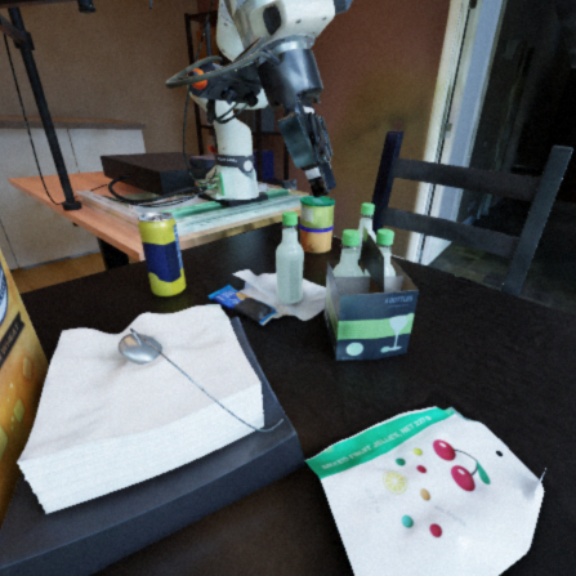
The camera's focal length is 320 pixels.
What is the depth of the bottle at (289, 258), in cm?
58.3
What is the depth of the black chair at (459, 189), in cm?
73.5
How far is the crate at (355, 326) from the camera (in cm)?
46.5
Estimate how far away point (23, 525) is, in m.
0.227
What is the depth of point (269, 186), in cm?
141.4
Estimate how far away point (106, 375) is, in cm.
29.7
